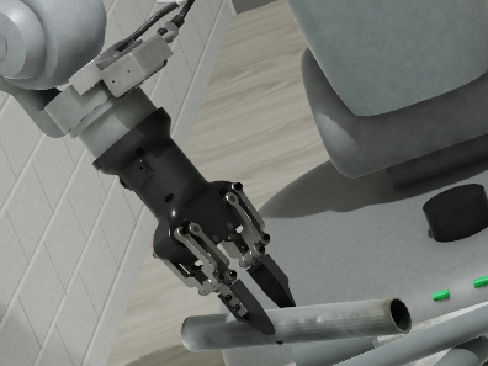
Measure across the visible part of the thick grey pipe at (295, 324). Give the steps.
Real span ≈ 2.9 cm
Edge pixels: (294, 306), (297, 343)
Span in pixels = √((297 − 294)² + (343 − 306)²) = 37 px
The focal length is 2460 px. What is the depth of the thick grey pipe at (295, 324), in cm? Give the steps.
Distance = focal length × real span ÷ span in pixels = 2460 × 2.9 ÷ 37 = 192.8 cm
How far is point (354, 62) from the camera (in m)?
2.273
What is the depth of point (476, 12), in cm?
227.4
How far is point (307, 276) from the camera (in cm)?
230.9
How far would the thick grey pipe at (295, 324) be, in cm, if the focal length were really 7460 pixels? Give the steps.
Distance = focal length × real span ÷ span in pixels = 7460 × 2.9 ÷ 37 = 584.7 cm
